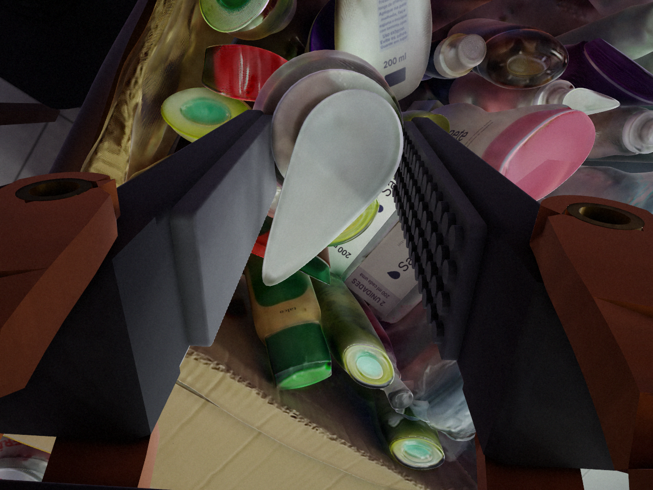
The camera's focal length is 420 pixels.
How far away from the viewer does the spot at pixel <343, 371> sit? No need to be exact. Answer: In camera coordinates, the spot at pixel <343, 371> has a depth of 43 centimetres.
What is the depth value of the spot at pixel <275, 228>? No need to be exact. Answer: The distance from the camera to the spot at pixel <275, 228> is 8 centimetres.
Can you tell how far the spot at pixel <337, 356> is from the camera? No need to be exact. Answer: In camera coordinates, the spot at pixel <337, 356> has a depth of 31 centimetres.
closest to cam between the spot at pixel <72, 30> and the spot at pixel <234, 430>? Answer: Between the spot at pixel <72, 30> and the spot at pixel <234, 430>, the lens is nearest to the spot at pixel <234, 430>.
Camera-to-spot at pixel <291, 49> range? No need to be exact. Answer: From the look of it, the spot at pixel <291, 49> is 41 centimetres from the camera.
